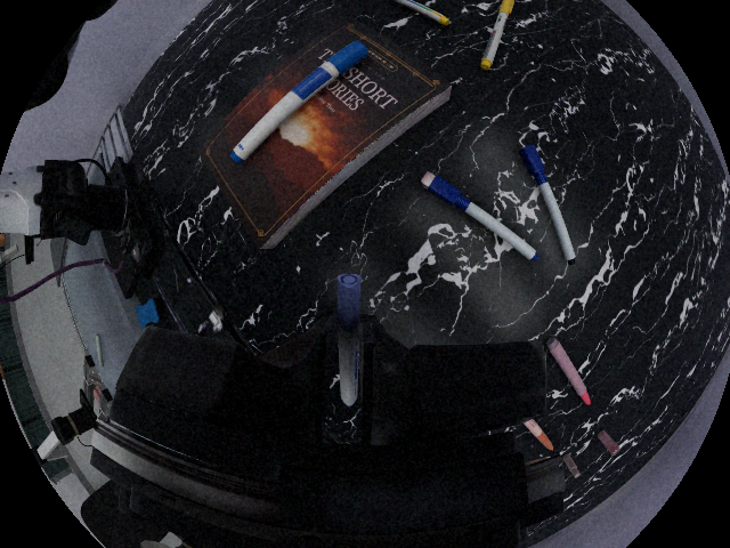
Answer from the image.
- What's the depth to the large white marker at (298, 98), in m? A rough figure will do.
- Approximately 0.17 metres
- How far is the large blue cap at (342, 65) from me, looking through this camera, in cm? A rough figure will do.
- Approximately 16 centimetres
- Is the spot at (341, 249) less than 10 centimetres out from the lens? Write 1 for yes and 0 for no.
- 0
